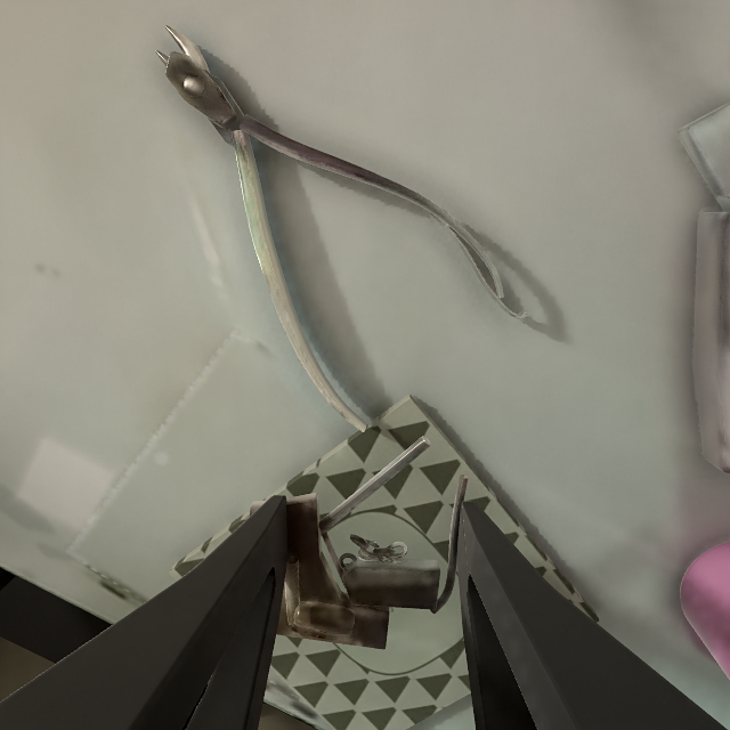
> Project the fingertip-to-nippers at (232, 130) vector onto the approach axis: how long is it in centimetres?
Still 4.7 cm.
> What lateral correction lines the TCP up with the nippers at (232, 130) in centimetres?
About 3.6 cm to the left, I think.
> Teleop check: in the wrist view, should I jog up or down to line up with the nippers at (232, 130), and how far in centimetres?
That's 7.7 cm up, gripper frame.
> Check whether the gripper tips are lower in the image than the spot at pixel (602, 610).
No.
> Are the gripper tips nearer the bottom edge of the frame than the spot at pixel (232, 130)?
Yes.
